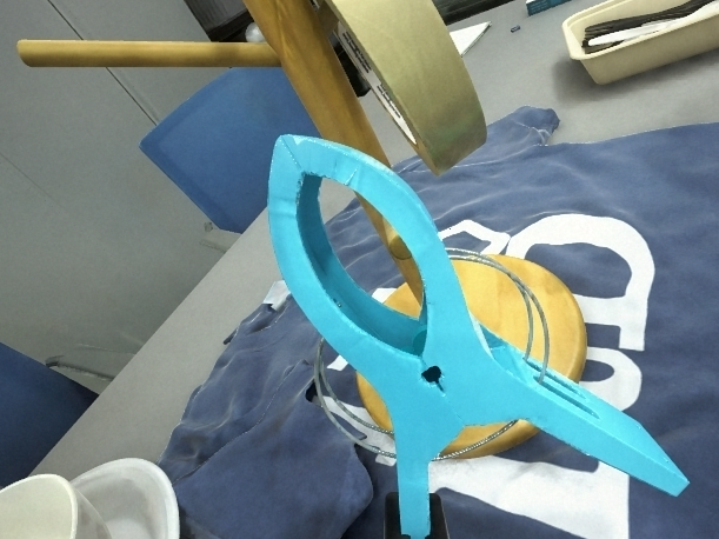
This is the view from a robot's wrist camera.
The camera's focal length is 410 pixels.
How far off is the beige tray at 673,45 from the blue clip at 475,367? (in mm) Answer in a sentence.
The distance is about 501 mm.

Which lies at a shorter distance from the camera: the beige tray at 673,45 or the beige tape roll at 420,90? Tell me briefly.
The beige tape roll.

From where this photo was taken, how far away is the wooden rack at 298,39? (in mm) Tell me briefly.
Roughly 160 mm from the viewpoint.

I want to know how far the beige tape roll at 420,90 is from the black plastic fork at 621,26. (in mm) Tell me briefly.
Just about 513 mm.

Say how far the wooden rack at 298,39 is from point 480,467. (in mm) Tell me briefly.
Close to 231 mm.

Which object lies further away from the lens, point 420,459 or the black plastic fork at 621,26? Answer in a sentence.
The black plastic fork at 621,26 is further away.

Point 419,160 and point 279,146: which one is nearer to the camera? Answer in a sentence.
I'd say point 279,146.

